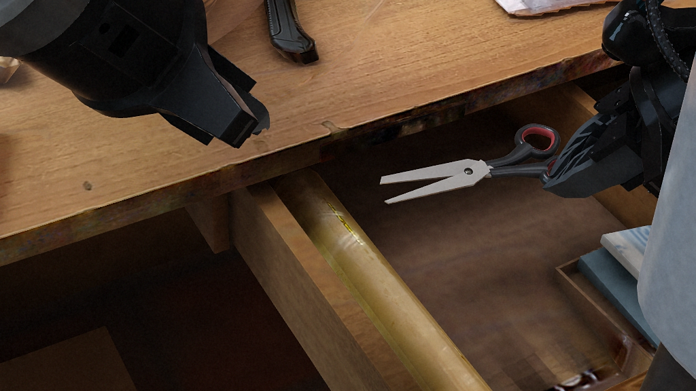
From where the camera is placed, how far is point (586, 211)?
2.758ft

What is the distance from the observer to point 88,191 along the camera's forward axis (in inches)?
25.61

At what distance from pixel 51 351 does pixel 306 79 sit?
1.902 feet

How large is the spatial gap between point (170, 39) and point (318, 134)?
30.3cm

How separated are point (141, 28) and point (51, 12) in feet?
0.14

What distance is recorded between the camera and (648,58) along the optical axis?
1.982 ft

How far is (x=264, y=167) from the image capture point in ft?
2.29

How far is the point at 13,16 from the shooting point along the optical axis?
35.0 cm

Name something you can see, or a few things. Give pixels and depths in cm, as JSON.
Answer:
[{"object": "utility knife", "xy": [281, 11], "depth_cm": 80.5}, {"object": "scissors", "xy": [471, 171], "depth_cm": 70.2}, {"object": "brown tray", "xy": [603, 316], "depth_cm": 71.8}]

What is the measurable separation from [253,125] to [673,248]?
17.8 centimetres

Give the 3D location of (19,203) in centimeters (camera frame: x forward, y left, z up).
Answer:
(63.7, 21.5, -0.6)

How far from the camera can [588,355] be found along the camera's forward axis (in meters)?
0.72

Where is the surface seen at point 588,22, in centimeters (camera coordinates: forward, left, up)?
(85.0, -21.1, 15.1)

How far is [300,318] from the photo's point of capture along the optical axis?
2.320ft

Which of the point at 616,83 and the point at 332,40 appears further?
the point at 616,83

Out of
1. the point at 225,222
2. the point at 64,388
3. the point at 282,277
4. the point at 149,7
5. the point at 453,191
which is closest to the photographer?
the point at 149,7

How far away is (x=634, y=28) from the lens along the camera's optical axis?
593 mm

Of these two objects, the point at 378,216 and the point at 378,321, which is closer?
the point at 378,321
